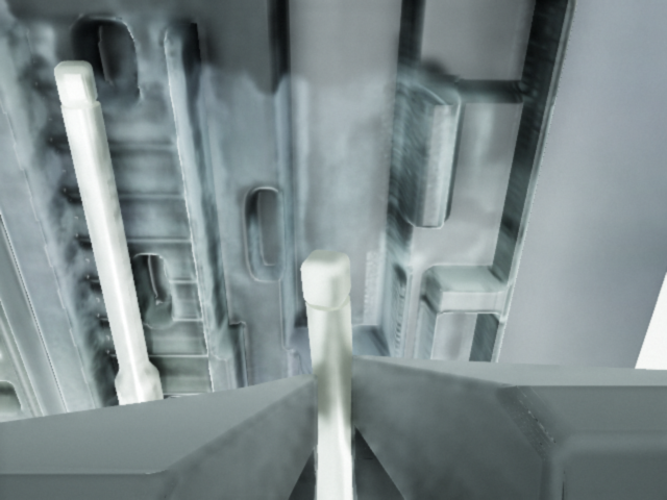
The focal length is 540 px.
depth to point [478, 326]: 14.4 cm
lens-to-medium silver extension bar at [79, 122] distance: 10.6 cm
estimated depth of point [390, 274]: 13.9 cm
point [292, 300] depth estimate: 14.8 cm
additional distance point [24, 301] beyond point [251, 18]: 2.2 cm
